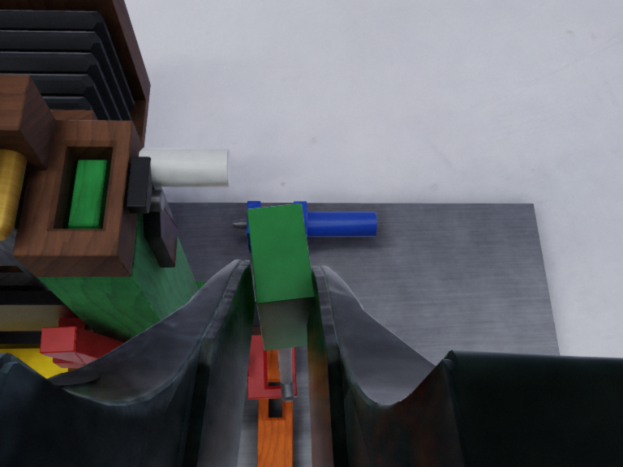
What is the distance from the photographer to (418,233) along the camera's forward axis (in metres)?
0.391

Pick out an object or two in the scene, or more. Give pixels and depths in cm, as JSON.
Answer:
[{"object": "green block", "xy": [281, 315], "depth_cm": 13.7}]

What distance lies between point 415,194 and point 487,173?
51 millimetres

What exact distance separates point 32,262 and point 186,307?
0.076m

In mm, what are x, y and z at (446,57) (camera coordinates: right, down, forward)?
(97, -127, 457)

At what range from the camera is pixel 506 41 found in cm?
46.5

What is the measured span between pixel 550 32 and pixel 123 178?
40.2 centimetres

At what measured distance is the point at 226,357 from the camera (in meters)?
0.105

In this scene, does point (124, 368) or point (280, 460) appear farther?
point (280, 460)

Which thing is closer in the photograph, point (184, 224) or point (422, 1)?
point (184, 224)

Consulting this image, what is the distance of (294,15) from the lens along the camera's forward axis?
467 millimetres

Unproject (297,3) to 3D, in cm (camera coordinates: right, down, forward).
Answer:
(-1.1, -17.1, 47.2)

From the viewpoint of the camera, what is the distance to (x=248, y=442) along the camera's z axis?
338 millimetres

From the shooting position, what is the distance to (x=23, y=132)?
0.496 feet

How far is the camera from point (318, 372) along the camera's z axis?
10.9 centimetres

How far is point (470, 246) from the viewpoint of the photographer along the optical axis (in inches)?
15.29

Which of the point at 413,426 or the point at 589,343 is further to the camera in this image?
the point at 589,343

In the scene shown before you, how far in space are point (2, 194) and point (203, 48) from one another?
0.324 metres
